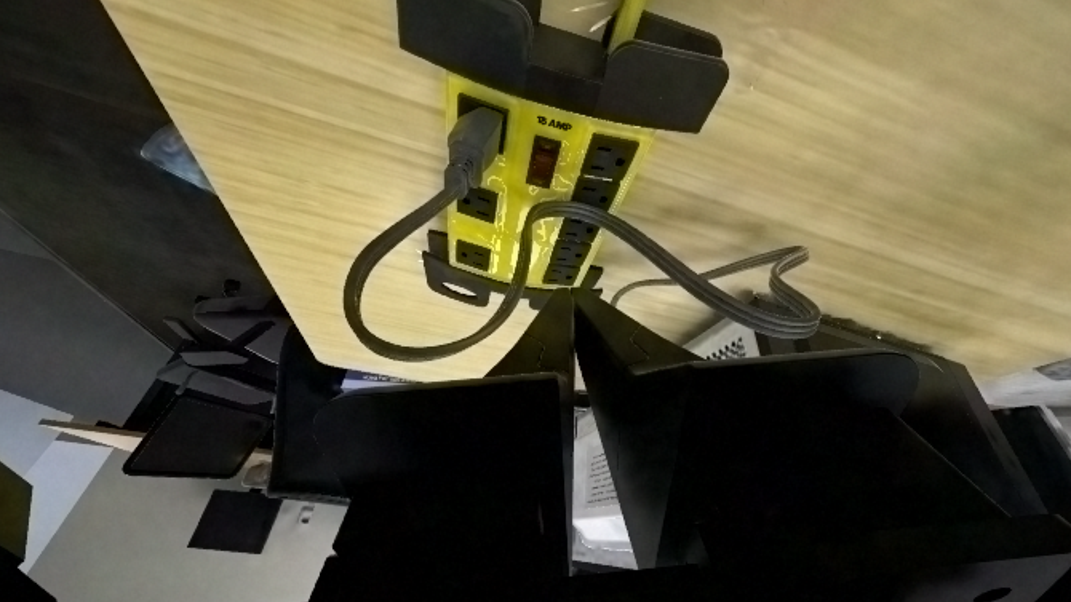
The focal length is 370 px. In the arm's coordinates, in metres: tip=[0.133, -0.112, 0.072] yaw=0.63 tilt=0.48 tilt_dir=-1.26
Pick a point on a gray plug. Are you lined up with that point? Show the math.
Gray plug: pixel (480, 144)
Spot straight below the gripper: (583, 97)
Error right in the picture ≈ -0.049 m
Error up in the picture ≈ -0.009 m
Picture right, in the arm's axes = (cos(yaw), sin(yaw)) = (cos(0.63), sin(0.63)) = (0.808, 0.589)
Picture up, in the arm's axes = (-sin(yaw), cos(yaw)) = (-0.589, 0.808)
Move = error right · picture right + error up · picture up = -0.049 · (0.808, 0.589) + (-0.009) · (-0.589, 0.808) = (-0.034, -0.036) m
Target = tip + move = (0.133, -0.112) + (-0.034, -0.036) = (0.099, -0.148) m
Distance to move = √((-0.034)² + (-0.036)²) = 0.050 m
Lined up (within 0.02 m)? 0.050 ≥ 0.02, so no
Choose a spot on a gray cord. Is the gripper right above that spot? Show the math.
Gray cord: pixel (614, 225)
Spot straight below the gripper: (583, 97)
Error right in the picture ≈ 0.023 m
Error up in the picture ≈ -0.064 m
Picture right, in the arm's axes = (cos(yaw), sin(yaw)) = (cos(0.63), sin(0.63)) = (0.808, 0.589)
Picture up, in the arm's axes = (-sin(yaw), cos(yaw)) = (-0.589, 0.808)
Move = error right · picture right + error up · picture up = 0.023 · (0.808, 0.589) + (-0.064) · (-0.589, 0.808) = (0.056, -0.038) m
Target = tip + move = (0.133, -0.112) + (0.056, -0.038) = (0.189, -0.150) m
Distance to move = √(0.056² + (-0.038)²) = 0.068 m
Lined up (within 0.02 m)? 0.068 ≥ 0.02, so no
